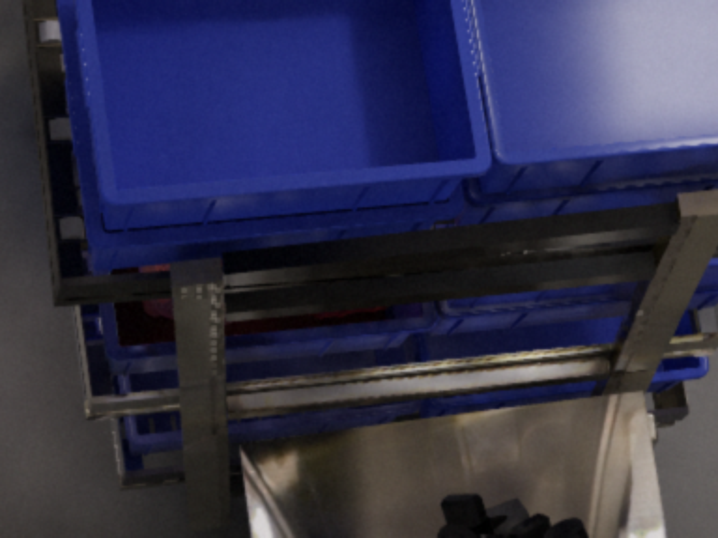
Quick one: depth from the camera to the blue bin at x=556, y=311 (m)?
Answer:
4.62 meters
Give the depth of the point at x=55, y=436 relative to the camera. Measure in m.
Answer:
5.43 meters
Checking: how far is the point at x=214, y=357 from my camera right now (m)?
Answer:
4.26 meters
